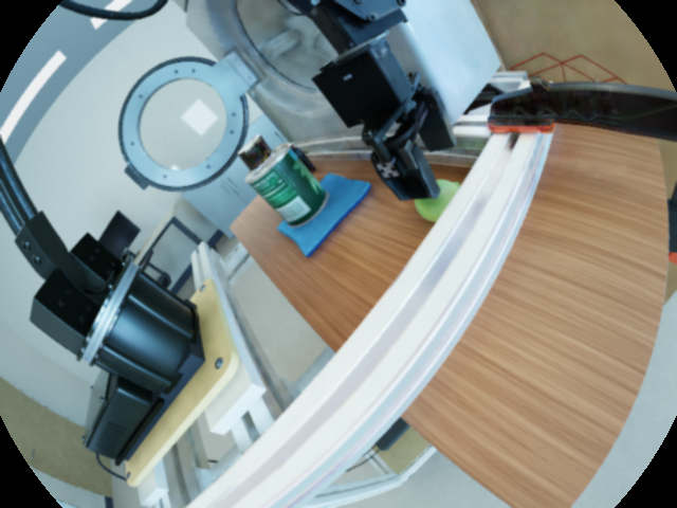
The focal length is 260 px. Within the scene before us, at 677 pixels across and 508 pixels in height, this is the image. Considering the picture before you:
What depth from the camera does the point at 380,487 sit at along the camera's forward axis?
418 millimetres

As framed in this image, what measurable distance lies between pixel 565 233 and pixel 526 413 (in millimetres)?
115

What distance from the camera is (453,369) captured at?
12.6cm

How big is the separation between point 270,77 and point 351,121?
31.9cm

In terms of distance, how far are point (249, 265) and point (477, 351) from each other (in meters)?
0.423

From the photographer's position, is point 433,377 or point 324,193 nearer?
point 433,377

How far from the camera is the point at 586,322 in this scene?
0.090 meters

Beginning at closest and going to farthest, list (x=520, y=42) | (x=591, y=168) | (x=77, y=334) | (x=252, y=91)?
(x=77, y=334) → (x=591, y=168) → (x=520, y=42) → (x=252, y=91)

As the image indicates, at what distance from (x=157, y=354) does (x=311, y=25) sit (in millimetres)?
474

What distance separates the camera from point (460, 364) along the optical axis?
0.125 m

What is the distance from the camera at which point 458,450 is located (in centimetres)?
9.5

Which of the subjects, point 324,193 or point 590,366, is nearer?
point 590,366

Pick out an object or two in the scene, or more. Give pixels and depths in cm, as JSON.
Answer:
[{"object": "blue cloth", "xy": [343, 189], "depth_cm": 30.8}, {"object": "large green tin can", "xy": [295, 193], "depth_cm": 28.2}, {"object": "washing machine door", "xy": [191, 126], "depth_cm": 36.2}]

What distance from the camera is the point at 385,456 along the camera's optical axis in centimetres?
56.9

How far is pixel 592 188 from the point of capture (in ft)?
0.402

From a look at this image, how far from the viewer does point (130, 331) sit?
131 millimetres

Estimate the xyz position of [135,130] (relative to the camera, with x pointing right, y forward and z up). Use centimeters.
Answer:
(-35.0, 31.4, 21.3)

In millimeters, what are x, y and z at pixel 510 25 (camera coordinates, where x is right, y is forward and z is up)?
(213, 179, 283)
